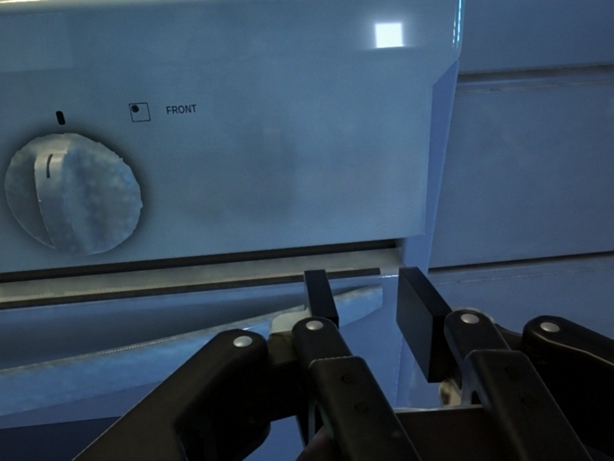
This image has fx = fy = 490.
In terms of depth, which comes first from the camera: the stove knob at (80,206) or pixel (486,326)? Pixel (486,326) is closer to the camera.
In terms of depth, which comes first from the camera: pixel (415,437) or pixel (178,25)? Pixel (415,437) is closer to the camera.
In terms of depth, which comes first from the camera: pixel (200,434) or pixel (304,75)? Pixel (200,434) is closer to the camera.
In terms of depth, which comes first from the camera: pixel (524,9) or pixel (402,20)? Pixel (402,20) is closer to the camera.
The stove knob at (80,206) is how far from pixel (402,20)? Estimated: 6.2 inches.
